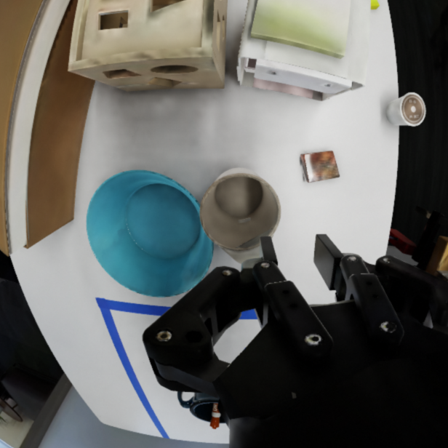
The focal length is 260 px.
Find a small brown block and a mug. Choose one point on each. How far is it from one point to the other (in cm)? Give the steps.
Small brown block: pixel (326, 166), depth ≈ 33.1 cm
Mug: pixel (254, 202), depth ≈ 35.5 cm
Offset across the image ≈ 10.8 cm
Depth offset = 35.5 − 33.1 = 2.4 cm
Distance = √(offset across the image² + depth offset²) = √(10.8² + 2.4²) = 11.1 cm
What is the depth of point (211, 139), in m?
0.338
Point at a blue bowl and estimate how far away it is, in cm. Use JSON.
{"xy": [145, 237], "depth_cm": 37.0}
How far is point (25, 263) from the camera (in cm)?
39.4
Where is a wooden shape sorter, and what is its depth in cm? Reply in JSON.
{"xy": [197, 62], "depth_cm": 20.1}
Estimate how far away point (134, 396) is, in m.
0.484
